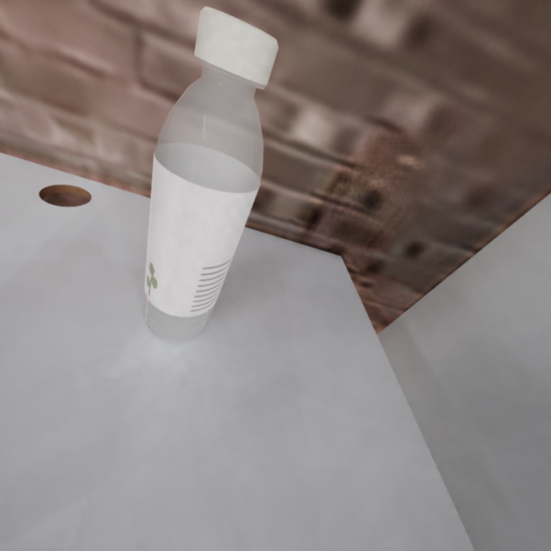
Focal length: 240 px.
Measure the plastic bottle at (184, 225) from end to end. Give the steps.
True size ≈ 19.8 cm
Opposite edges: (147, 324), (240, 76)
Size in pixels = √((240 − 147)² + (324 − 76)²) = 265 px
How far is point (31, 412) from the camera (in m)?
0.167
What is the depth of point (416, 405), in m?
0.493
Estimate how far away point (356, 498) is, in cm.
19.1
